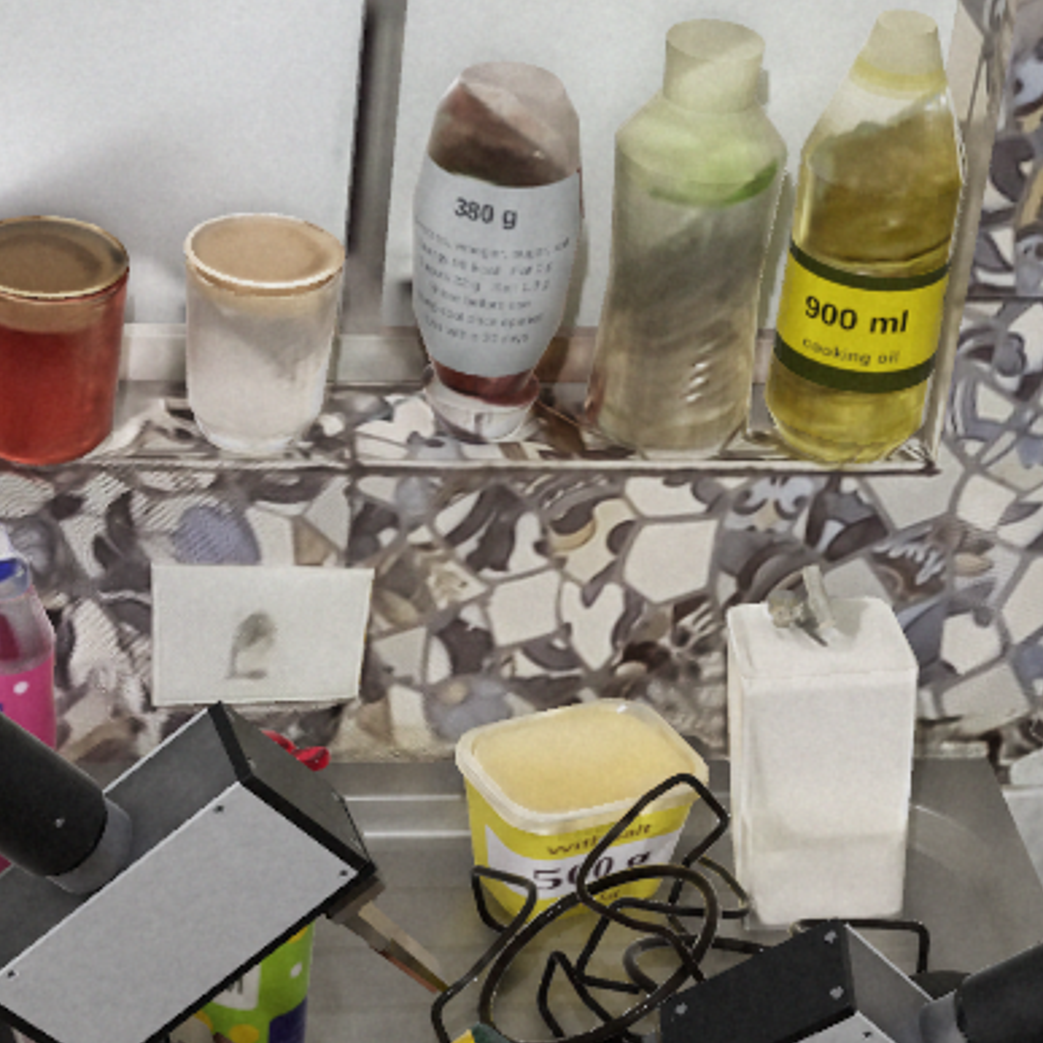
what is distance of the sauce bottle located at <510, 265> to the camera 2.03 m.
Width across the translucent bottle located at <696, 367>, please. 0.08 m.
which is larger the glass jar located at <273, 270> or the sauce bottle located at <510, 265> The sauce bottle.
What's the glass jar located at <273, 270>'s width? 0.07 m.
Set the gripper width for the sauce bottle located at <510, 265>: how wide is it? 0.08 m.
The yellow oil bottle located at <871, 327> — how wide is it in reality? 0.08 m.
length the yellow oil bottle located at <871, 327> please 0.22 m.
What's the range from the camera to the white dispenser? 2.09 m.
